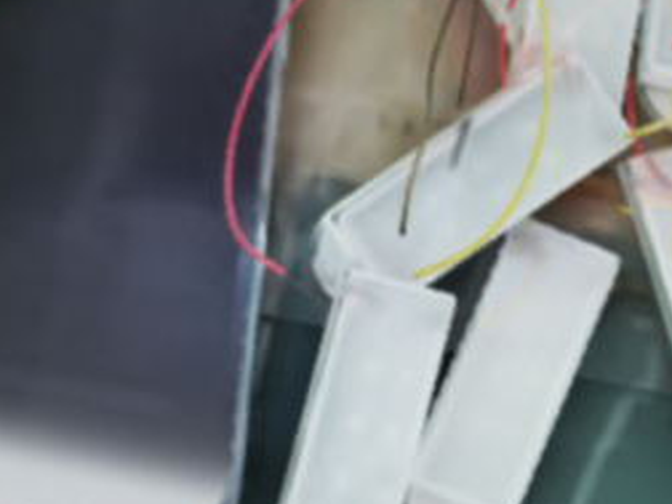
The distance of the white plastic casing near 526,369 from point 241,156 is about 61 millimetres.
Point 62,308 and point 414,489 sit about 68 millimetres from each other.
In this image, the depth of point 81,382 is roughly 340 millimetres.
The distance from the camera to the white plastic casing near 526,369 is 350 millimetres.
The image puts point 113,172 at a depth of 348 millimetres.
